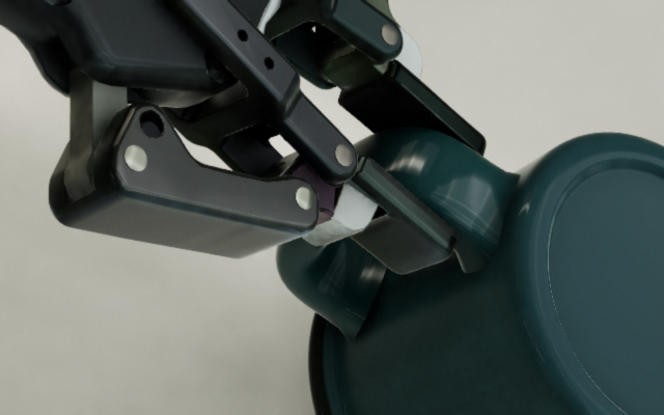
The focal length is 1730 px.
- Range to the spot at (226, 89)?
A: 41.8 cm
B: 22.5 cm
- A
- Which is more close to camera, the spot at (541, 342) or the spot at (544, 70)?
A: the spot at (541, 342)
B: the spot at (544, 70)
- A
- The spot at (99, 180) or the spot at (489, 77): which one is nearer the camera?
A: the spot at (99, 180)
B: the spot at (489, 77)
- A
- camera to the spot at (524, 208) distance pls
A: 43.9 cm
B: 12.3 cm
C: 23.2 cm
- A
- Along the viewing direction, how far away is the spot at (429, 365)?
A: 180.7 cm
B: 45.8 cm
C: 91.0 cm
D: 358.9 cm
- B
- Please compute the straight-line distance between the spot at (99, 180) and the spot at (544, 70).
A: 116.4 cm
B: 231.1 cm
C: 29.5 cm
D: 58.7 cm
- C
